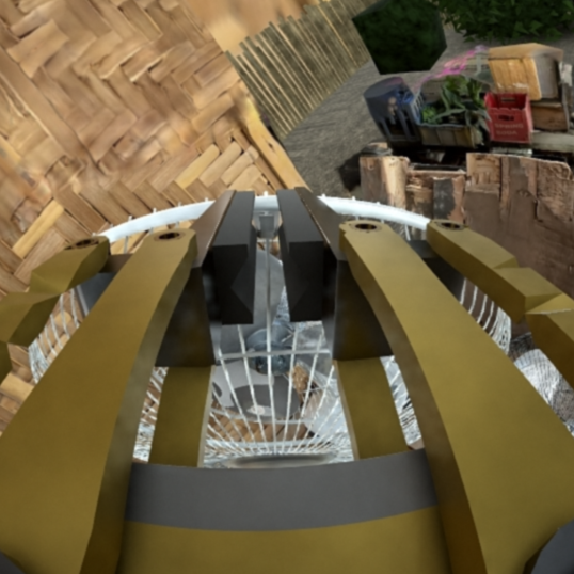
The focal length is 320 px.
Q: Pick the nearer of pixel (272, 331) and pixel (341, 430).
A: pixel (272, 331)
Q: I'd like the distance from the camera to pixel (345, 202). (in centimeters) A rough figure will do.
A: Maybe 14 centimetres.
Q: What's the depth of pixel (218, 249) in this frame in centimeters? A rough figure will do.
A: About 7 centimetres from the camera.
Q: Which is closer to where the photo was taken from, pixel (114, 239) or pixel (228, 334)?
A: Pixel (114, 239) is nearer the lens.
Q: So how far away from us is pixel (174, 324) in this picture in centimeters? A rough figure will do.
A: Approximately 6 centimetres.
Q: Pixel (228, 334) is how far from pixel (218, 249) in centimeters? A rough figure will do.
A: That's roughly 45 centimetres.
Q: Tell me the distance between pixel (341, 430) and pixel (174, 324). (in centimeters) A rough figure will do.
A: 78 centimetres or so.
